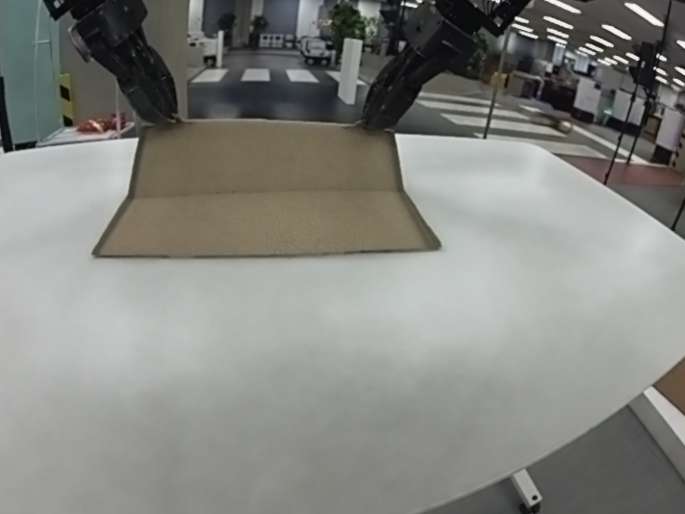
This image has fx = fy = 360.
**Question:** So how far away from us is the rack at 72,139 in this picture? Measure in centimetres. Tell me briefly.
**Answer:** 150.2 cm, roughly.

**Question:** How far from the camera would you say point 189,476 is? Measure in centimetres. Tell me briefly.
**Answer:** About 15.5 cm.

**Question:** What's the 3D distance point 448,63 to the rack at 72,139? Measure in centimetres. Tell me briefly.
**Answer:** The distance is about 202.4 cm.

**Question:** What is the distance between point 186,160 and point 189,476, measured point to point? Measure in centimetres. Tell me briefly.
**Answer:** approx 33.6 cm

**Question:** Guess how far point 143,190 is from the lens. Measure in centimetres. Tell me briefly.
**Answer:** Around 37.1 cm.

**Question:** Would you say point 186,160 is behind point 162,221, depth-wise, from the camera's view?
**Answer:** Yes.

